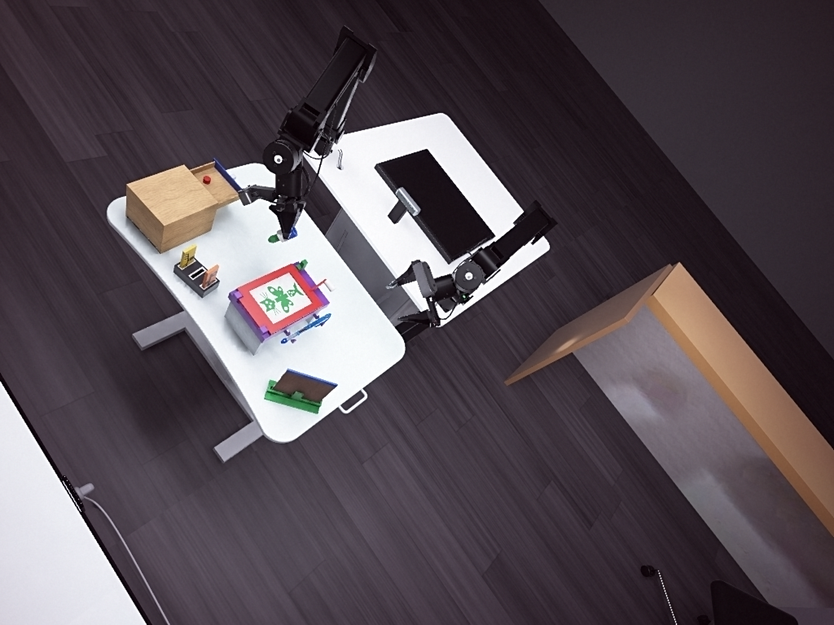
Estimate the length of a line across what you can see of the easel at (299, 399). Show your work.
True size ≈ 13.4 cm
Edges: (266, 389), (320, 406)
Size in pixels = √((320 − 266)² + (406 − 389)²) = 57 px
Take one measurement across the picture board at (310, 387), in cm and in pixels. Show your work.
True size ≈ 11.6 cm
Edges: (279, 378), (328, 393)
Size in pixels = √((328 − 279)² + (393 − 378)²) = 51 px
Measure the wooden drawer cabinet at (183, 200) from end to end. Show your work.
True size ≈ 26.7 cm
Edges: (133, 223), (236, 176)
Size in pixels = √((236 − 133)² + (223 − 176)²) = 113 px
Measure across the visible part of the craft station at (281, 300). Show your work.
True size ≈ 22.1 cm
Edges: (233, 328), (315, 282)
Size in pixels = √((315 − 233)² + (328 − 282)²) = 94 px
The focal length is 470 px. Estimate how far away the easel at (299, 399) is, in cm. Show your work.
Depth = focal length × true size ÷ size in pixels = 470 × 13.4 ÷ 57 = 110.5 cm
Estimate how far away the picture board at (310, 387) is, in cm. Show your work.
Depth = focal length × true size ÷ size in pixels = 470 × 11.6 ÷ 51 = 106.9 cm
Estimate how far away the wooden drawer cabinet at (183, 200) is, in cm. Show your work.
Depth = focal length × true size ÷ size in pixels = 470 × 26.7 ÷ 113 = 111.1 cm
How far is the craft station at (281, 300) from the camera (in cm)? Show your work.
Depth = focal length × true size ÷ size in pixels = 470 × 22.1 ÷ 94 = 110.5 cm
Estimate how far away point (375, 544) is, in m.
1.723
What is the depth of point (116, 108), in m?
2.009
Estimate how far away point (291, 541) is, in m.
1.593
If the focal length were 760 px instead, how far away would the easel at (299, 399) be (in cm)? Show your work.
Depth = focal length × true size ÷ size in pixels = 760 × 13.4 ÷ 57 = 178.7 cm
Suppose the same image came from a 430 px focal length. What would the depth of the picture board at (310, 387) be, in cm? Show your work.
Depth = focal length × true size ÷ size in pixels = 430 × 11.6 ÷ 51 = 97.8 cm
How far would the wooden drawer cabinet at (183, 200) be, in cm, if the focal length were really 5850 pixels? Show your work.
Depth = focal length × true size ÷ size in pixels = 5850 × 26.7 ÷ 113 = 1382.3 cm
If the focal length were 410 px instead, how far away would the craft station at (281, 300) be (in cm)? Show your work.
Depth = focal length × true size ÷ size in pixels = 410 × 22.1 ÷ 94 = 96.4 cm
